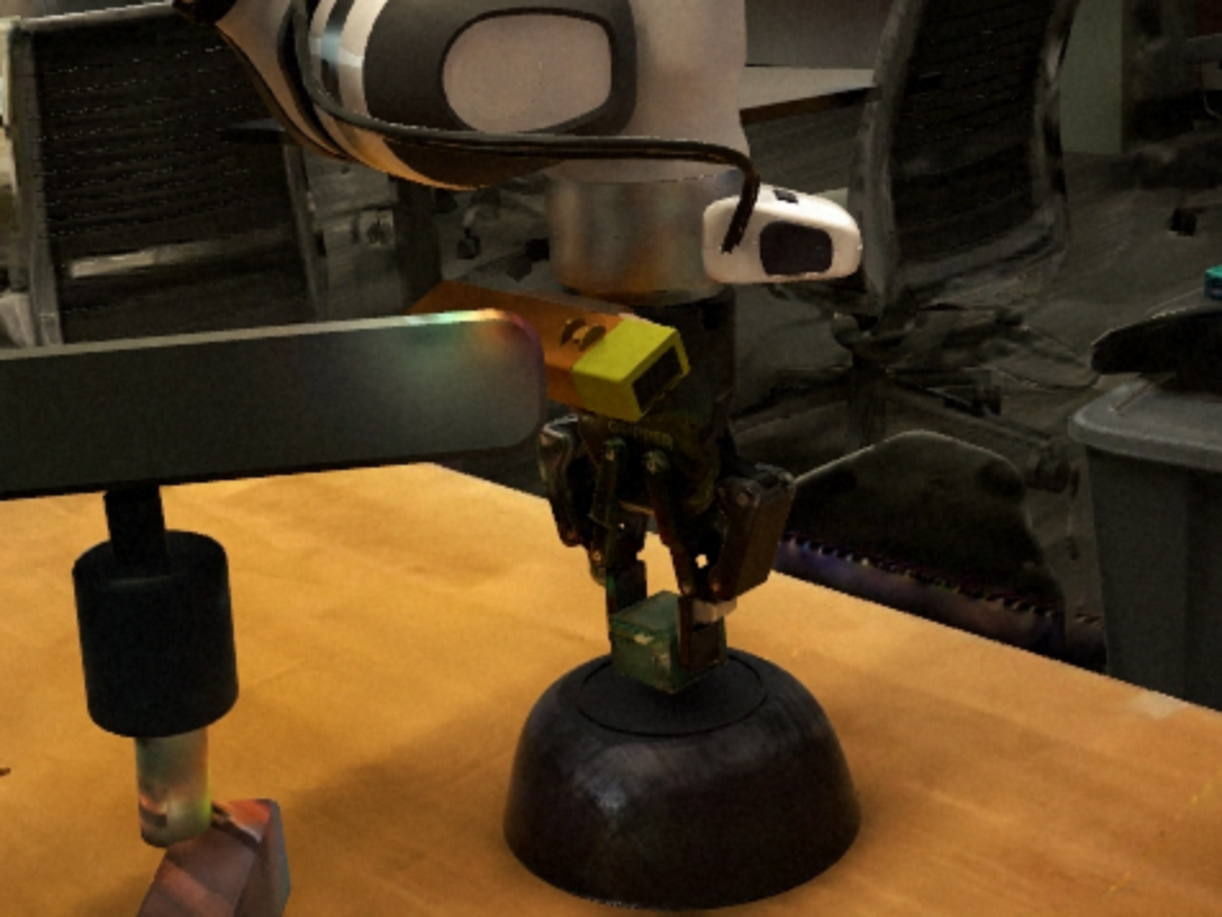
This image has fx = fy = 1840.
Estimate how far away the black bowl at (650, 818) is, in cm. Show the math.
Real size ~ 15.9 cm
Opposite edges: (506, 788), (851, 773)
Apparent size = sqrt((851 - 506)**2 + (788 - 773)**2) = 345 px
Distance from the camera = focal length * real size / apparent size = 1840 * 15.9 / 345 = 84.8 cm
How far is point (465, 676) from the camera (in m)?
1.038
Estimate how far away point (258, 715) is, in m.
1.016
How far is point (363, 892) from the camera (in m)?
0.842
